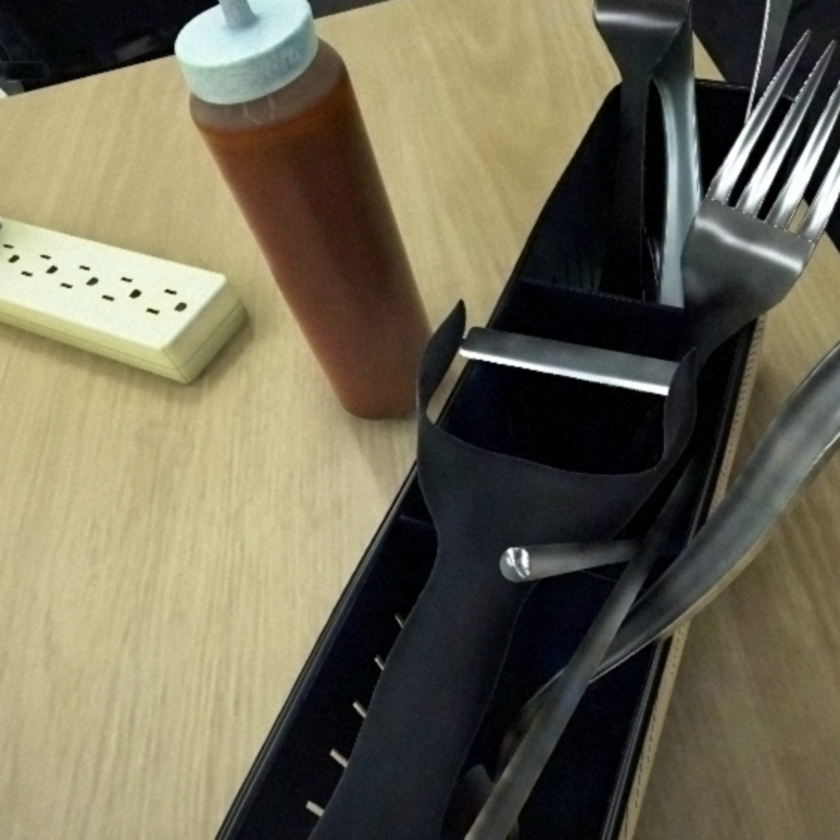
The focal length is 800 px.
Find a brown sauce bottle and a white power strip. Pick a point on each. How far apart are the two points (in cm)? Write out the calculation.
Brown sauce bottle: at (318, 187), depth ≈ 24.0 cm
White power strip: at (76, 279), depth ≈ 38.1 cm
Gap across the image ≈ 14.7 cm
Depth gap = 38.1 - 24.0 = 14.1 cm
Total distance = √(gap across the image² + depth gap²) = √(14.7² + 14.1²) = 20.4 cm
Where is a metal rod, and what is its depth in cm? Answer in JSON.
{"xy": [573, 558], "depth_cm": 11.0}
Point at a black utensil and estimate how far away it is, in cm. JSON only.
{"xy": [463, 642], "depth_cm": 13.1}
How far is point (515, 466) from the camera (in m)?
0.153
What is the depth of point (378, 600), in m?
0.163
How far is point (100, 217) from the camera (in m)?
0.457
